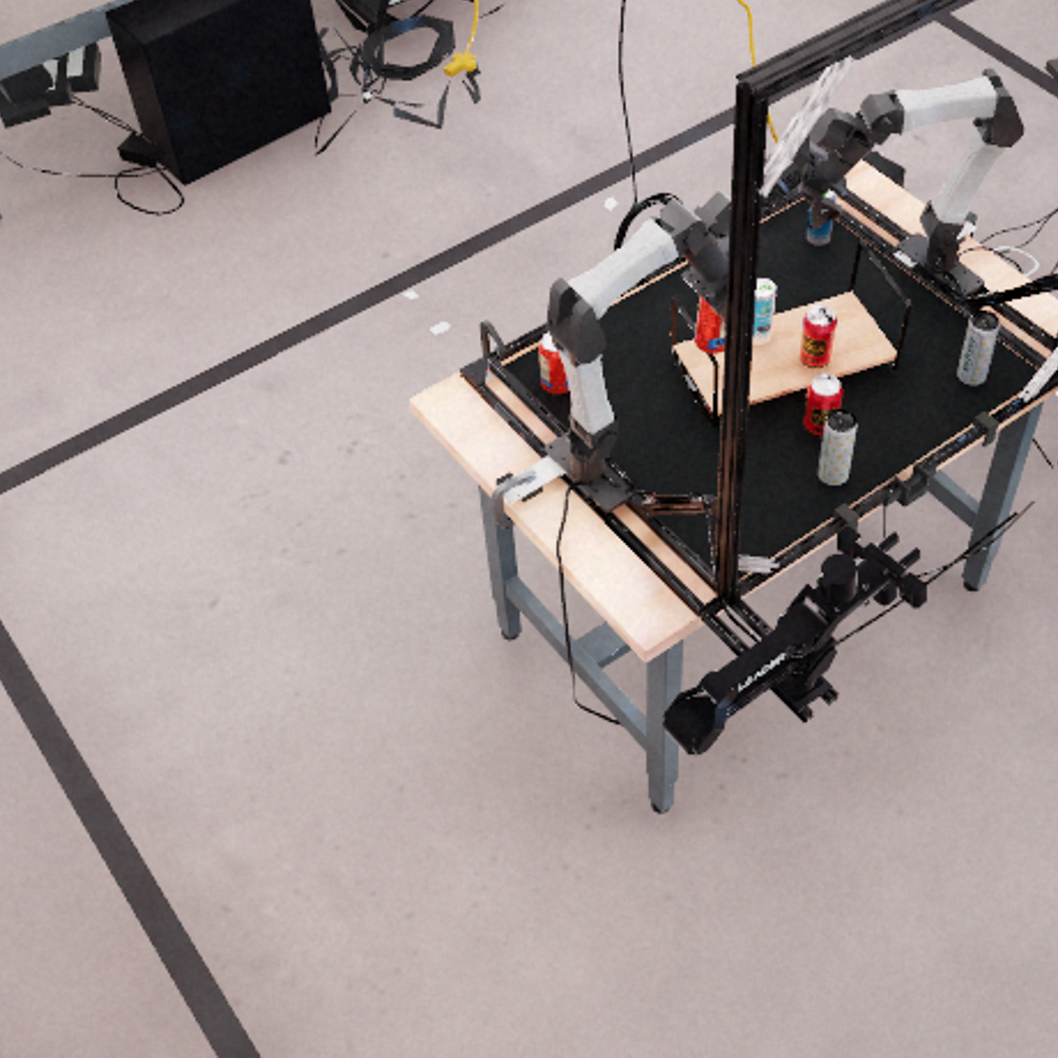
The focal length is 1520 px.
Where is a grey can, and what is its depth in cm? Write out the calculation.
Position in the image: (974, 371)
Edges: (969, 384), (987, 310)
Size in the image = √((987 − 969)² + (384 − 310)²) = 76 px
True size ≈ 15.7 cm
Distance = focal length × true size / size in the image = 1520 × 15.7 / 76 = 314.0 cm
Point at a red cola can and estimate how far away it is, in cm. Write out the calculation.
Position in the image: (817, 346)
Edges: (813, 367), (822, 306)
Size in the image = √((822 − 813)² + (367 − 306)²) = 62 px
True size ≈ 12.3 cm
Distance = focal length × true size / size in the image = 1520 × 12.3 / 62 = 301.5 cm
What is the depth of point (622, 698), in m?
3.245
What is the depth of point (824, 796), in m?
3.376
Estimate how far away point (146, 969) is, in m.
3.159
